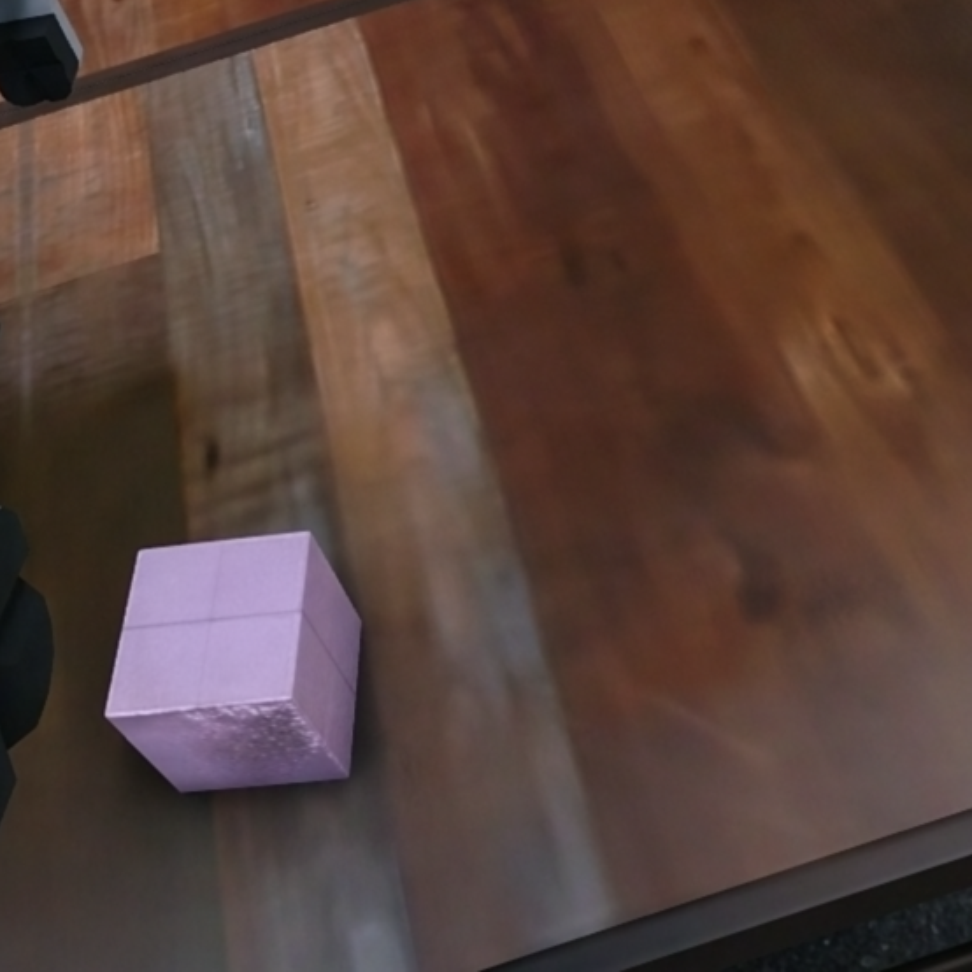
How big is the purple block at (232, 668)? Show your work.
True size ≈ 6.8 cm
Edge pixels: (222, 540), (243, 787)
Apparent size = √((243 - 222)² + (787 - 540)²) = 248 px
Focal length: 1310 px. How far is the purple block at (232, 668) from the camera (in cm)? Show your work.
Depth = focal length · true size / apparent size = 1310 · 6.8 / 248 = 35.9 cm
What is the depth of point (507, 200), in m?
0.495
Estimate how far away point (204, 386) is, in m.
0.464
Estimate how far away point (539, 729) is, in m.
0.358
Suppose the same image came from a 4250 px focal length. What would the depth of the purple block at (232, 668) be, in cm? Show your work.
Depth = focal length · true size / apparent size = 4250 · 6.8 / 248 = 116.5 cm
